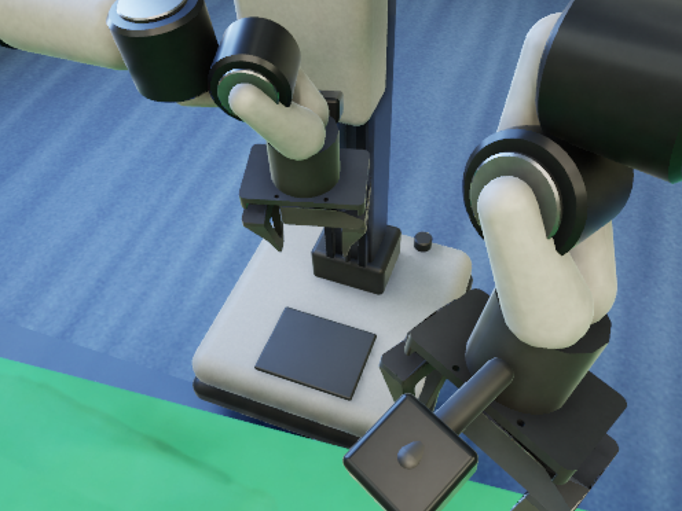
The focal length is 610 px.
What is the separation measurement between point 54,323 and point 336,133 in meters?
1.258

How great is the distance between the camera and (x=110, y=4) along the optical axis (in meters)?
0.417

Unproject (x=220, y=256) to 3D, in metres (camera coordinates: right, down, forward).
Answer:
(-0.311, 0.002, 1.608)

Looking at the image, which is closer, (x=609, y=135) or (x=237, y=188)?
(x=609, y=135)

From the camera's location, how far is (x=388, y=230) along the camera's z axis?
127.7cm

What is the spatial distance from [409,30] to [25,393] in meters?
1.983

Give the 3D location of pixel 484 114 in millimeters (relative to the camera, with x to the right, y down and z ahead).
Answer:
(457, -448, 1924)

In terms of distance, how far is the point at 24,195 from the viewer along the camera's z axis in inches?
69.43

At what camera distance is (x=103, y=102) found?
2.011 meters

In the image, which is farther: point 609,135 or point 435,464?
point 435,464

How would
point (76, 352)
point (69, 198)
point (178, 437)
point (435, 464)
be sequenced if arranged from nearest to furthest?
1. point (435, 464)
2. point (178, 437)
3. point (76, 352)
4. point (69, 198)

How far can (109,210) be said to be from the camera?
1.718 metres

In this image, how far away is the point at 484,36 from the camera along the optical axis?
86.17 inches

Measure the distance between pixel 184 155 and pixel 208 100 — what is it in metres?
1.462

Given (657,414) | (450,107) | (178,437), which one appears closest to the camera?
(178,437)

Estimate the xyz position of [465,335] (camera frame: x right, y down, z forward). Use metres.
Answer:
(0.066, 0.043, 0.322)

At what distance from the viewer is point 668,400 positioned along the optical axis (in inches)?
51.90

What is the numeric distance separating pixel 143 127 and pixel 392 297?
3.568 feet

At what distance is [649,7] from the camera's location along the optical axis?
193 millimetres

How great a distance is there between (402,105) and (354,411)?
1151 millimetres

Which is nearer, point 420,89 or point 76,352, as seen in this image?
point 76,352

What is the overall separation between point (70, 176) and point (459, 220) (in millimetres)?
1120

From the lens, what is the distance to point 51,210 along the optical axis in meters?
1.725
